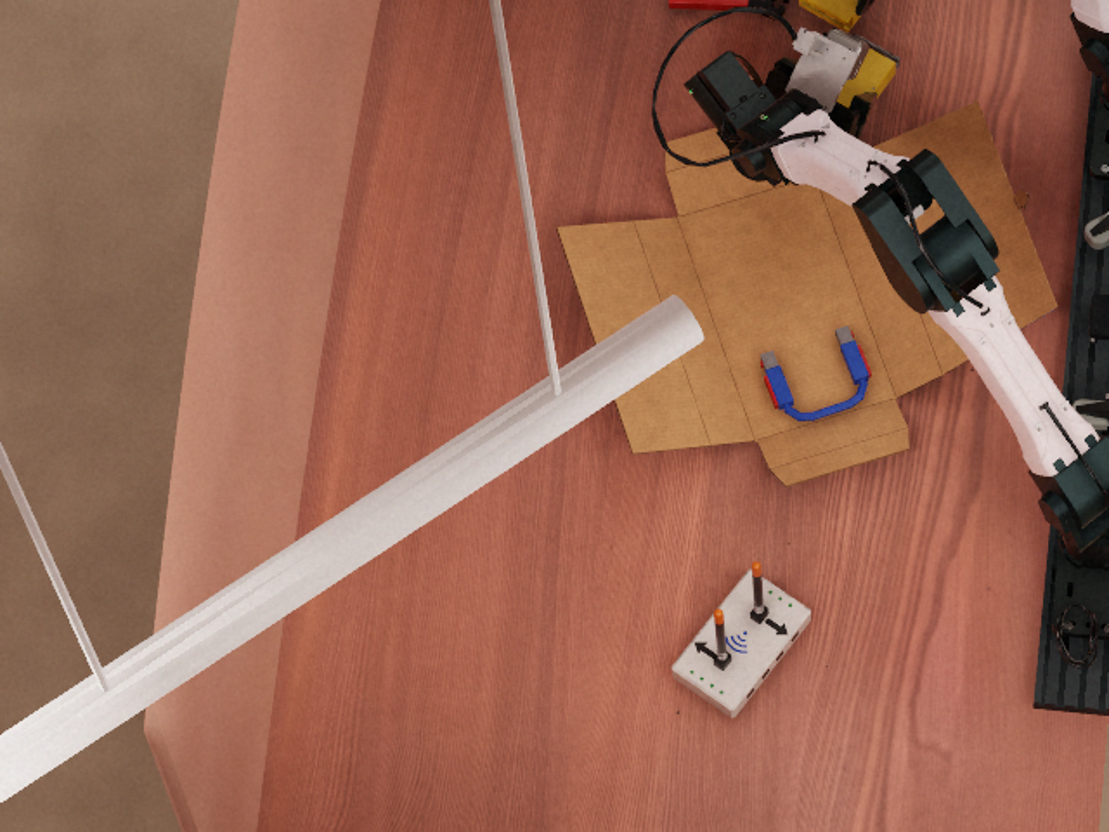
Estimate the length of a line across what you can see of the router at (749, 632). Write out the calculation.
Real size ≈ 13.2 cm
Edges: (700, 695), (782, 591)
Size in the image = √((782 − 700)² + (695 − 591)²) = 132 px
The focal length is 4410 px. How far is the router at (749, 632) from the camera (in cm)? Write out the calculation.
Depth = focal length × real size ÷ size in the image = 4410 × 13.2 ÷ 132 = 441.0 cm
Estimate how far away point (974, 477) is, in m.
4.381
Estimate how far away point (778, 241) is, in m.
4.498
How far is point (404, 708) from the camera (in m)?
4.321
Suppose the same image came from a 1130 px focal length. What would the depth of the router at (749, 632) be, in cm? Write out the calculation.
Depth = focal length × real size ÷ size in the image = 1130 × 13.2 ÷ 132 = 113.0 cm
